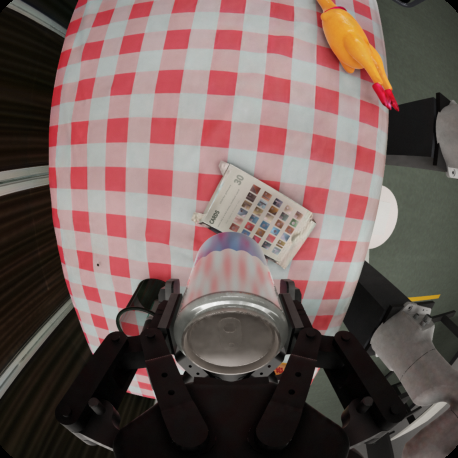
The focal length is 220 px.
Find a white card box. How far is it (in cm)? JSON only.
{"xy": [270, 215], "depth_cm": 31.9}
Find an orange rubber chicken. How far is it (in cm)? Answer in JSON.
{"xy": [345, 48], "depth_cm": 20.3}
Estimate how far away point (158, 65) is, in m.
0.259
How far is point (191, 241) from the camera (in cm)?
33.6
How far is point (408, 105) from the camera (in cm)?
33.6
